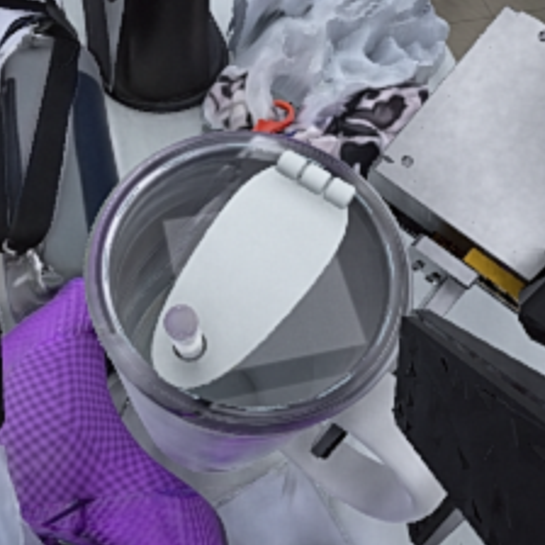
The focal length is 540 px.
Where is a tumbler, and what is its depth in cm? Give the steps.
Pixel: (302, 256)
Edge pixels: (85, 283), (413, 283)
Size in pixels = 413 − 85 = 328 px
True size ≈ 9.9 cm
Distance = focal length × true size / size in pixels = 540 × 9.9 / 328 = 16.3 cm
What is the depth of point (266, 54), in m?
0.48
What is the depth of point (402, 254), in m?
0.17
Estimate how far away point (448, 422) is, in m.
0.08
